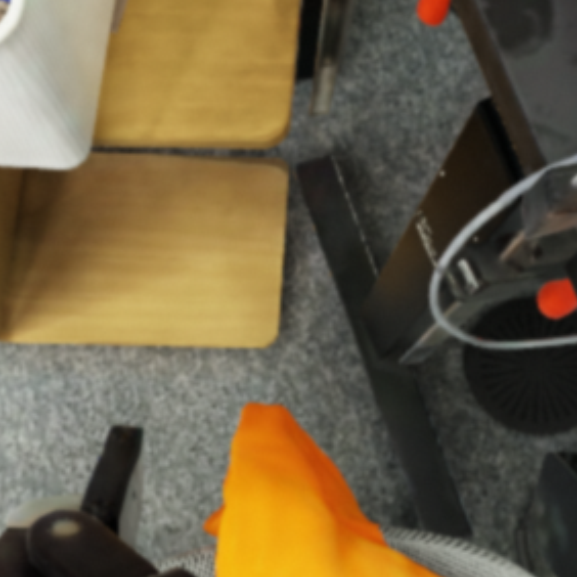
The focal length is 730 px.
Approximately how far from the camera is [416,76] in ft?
4.318

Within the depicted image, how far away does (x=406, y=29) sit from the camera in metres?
1.342

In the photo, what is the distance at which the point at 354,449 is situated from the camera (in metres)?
1.125

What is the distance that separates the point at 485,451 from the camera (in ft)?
3.723

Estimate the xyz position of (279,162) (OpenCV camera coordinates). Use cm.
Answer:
(-1.9, -19.9, 122.7)

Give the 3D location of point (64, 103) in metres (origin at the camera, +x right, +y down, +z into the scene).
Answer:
(-0.135, -0.109, 0.443)

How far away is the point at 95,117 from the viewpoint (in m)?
0.513

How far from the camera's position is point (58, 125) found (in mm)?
451

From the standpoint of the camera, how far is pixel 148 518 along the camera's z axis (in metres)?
1.076

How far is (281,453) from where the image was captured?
0.317m

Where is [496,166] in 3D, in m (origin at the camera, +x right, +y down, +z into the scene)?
(0.149, -0.085, 0.562)

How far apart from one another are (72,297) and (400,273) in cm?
55.3

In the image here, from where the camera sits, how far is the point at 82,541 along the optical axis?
0.338 feet
